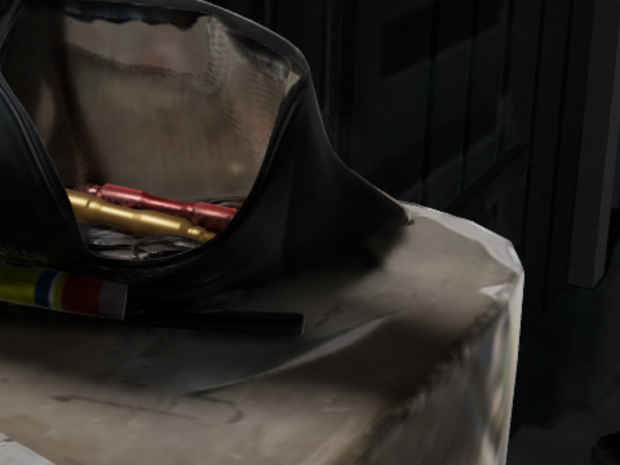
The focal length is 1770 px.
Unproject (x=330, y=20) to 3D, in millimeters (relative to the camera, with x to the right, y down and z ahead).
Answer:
(14, -153, 1273)

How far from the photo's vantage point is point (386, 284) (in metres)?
0.641

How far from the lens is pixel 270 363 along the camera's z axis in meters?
0.576

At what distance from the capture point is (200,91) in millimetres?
703

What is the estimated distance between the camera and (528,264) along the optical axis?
192.8cm

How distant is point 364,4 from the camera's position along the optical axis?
1331 millimetres

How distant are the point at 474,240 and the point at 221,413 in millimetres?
178

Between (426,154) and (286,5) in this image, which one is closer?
(286,5)

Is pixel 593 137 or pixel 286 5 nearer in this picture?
pixel 286 5

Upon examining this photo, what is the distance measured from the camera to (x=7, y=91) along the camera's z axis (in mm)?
622

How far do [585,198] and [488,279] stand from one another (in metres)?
1.451

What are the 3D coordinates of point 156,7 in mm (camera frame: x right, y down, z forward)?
(-59, -87, 678)

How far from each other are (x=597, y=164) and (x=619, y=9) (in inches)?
7.28

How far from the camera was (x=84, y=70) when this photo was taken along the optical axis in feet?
2.279

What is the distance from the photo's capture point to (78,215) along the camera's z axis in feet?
2.197

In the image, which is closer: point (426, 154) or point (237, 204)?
point (237, 204)

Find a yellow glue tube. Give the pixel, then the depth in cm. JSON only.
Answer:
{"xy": [51, 291], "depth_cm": 59.1}

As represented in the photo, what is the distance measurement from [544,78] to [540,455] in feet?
1.310
